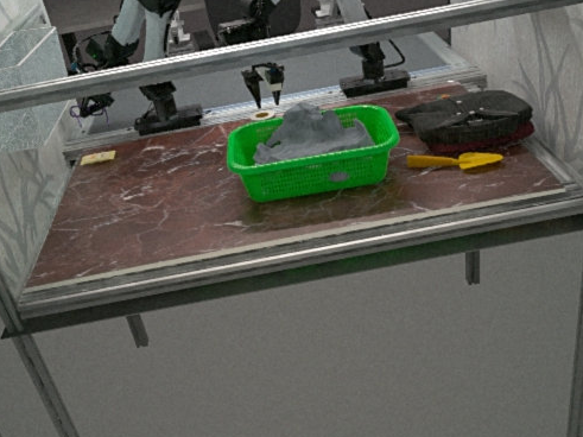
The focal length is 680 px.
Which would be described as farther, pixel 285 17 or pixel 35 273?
pixel 285 17

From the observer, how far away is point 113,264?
4.502 ft

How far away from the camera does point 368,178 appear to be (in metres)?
1.487

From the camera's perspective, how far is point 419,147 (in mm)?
1626

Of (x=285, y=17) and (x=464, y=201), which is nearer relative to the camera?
(x=464, y=201)

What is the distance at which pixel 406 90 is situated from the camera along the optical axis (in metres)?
1.969

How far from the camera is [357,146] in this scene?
149.8 cm

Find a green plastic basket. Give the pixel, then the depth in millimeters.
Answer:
[384, 125], 1564 millimeters

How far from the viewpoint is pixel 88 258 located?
141.0cm

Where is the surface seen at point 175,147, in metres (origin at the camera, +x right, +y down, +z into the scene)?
(-0.316, -0.190, 1.864)

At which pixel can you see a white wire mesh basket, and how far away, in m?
(52, 42), 1.634 m

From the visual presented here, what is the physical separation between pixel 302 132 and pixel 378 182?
0.817 ft

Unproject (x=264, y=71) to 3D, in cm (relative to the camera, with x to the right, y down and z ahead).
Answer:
(-6.9, -37.4, 176.9)

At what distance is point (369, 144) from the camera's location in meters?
1.527

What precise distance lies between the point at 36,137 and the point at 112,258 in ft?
1.155

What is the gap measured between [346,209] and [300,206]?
104mm

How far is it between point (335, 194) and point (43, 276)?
63.3cm

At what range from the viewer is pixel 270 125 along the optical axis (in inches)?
64.93
